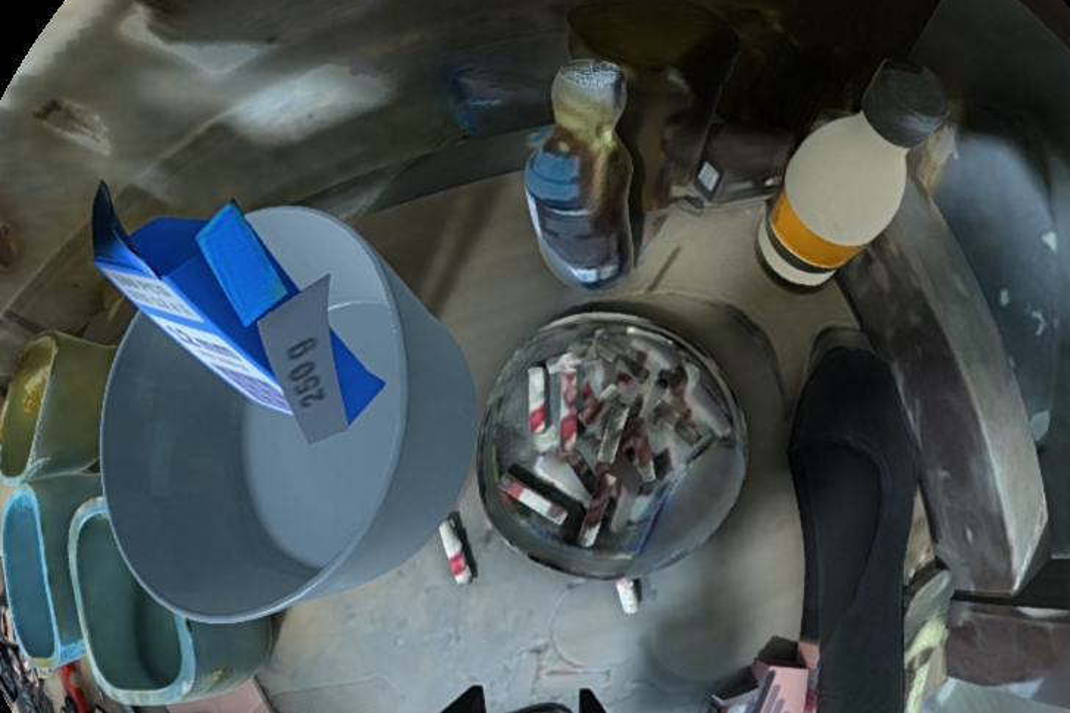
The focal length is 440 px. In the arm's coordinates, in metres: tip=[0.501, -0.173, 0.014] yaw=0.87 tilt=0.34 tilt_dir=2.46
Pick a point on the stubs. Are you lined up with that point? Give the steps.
Stubs: pixel (568, 434)
Spot straight below the gripper: (544, 637)
Error right in the image ≈ 0.010 m
Error up in the image ≈ 0.090 m
Image right, in the arm's axes = (cos(yaw), sin(yaw)) = (cos(0.87), sin(0.87)) = (0.645, 0.764)
Image up, in the arm's axes = (-sin(yaw), cos(yaw)) = (-0.764, 0.645)
Move = error right · image right + error up · image up = 0.010 · (0.645, 0.764) + 0.090 · (-0.764, 0.645) = (-0.062, 0.066) m
Goal = tip + move = (0.501, -0.173) + (-0.062, 0.066) = (0.439, -0.107) m
Distance to move = √((-0.062)² + 0.066²) = 0.091 m
Lined up (within 0.02 m)? 0.091 ≥ 0.02, so no
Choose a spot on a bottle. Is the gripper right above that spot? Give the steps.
Bottle: pixel (593, 247)
Spot straight below the gripper: (544, 637)
Error right in the image ≈ 0.021 m
Error up in the image ≈ 0.166 m
Image right, in the arm's axes = (cos(yaw), sin(yaw)) = (cos(0.87), sin(0.87)) = (0.645, 0.764)
Image up, in the arm's axes = (-sin(yaw), cos(yaw)) = (-0.764, 0.645)
Move = error right · image right + error up · image up = 0.021 · (0.645, 0.764) + 0.166 · (-0.764, 0.645) = (-0.113, 0.123) m
Goal = tip + move = (0.501, -0.173) + (-0.113, 0.123) = (0.388, -0.050) m
Distance to move = √((-0.113)² + 0.123²) = 0.167 m
Lined up (within 0.02 m)? 0.167 ≥ 0.02, so no
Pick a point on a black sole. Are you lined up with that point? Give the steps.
Black sole: pixel (844, 612)
Spot straight below the gripper: (544, 637)
Error right in the image ≈ 0.139 m
Error up in the image ≈ 0.002 m
Image right, in the arm's axes = (cos(yaw), sin(yaw)) = (cos(0.87), sin(0.87)) = (0.645, 0.764)
Image up, in the arm's axes = (-sin(yaw), cos(yaw)) = (-0.764, 0.645)
Move = error right · image right + error up · image up = 0.139 · (0.645, 0.764) + 0.002 · (-0.764, 0.645) = (0.088, 0.107) m
Goal = tip + move = (0.501, -0.173) + (0.088, 0.107) = (0.589, -0.066) m
Distance to move = √(0.088² + 0.107²) = 0.139 m
Lined up (within 0.02 m)? 0.139 ≥ 0.02, so no
